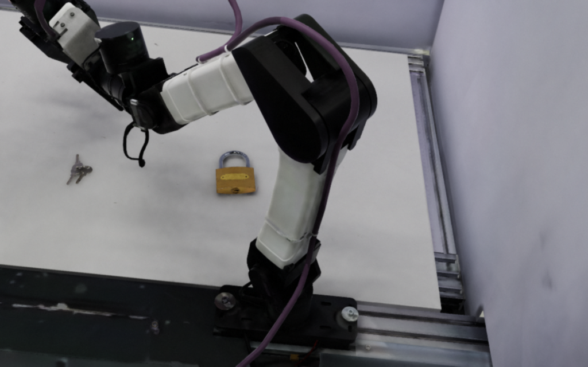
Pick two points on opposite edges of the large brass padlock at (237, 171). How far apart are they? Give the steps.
Actual span ≈ 6.6 cm
Opposite edges: (215, 173), (253, 171)
Span in the image = √((253 − 215)² + (173 − 171)²) = 38 px
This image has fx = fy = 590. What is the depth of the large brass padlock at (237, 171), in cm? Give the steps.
Distance from the camera = focal length × actual span / span in the image = 590 × 6.6 / 38 = 102.5 cm
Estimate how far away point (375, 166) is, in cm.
110.8
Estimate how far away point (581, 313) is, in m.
0.584
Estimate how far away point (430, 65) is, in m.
1.434
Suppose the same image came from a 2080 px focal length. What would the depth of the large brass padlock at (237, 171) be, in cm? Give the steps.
Distance from the camera = focal length × actual span / span in the image = 2080 × 6.6 / 38 = 361.3 cm
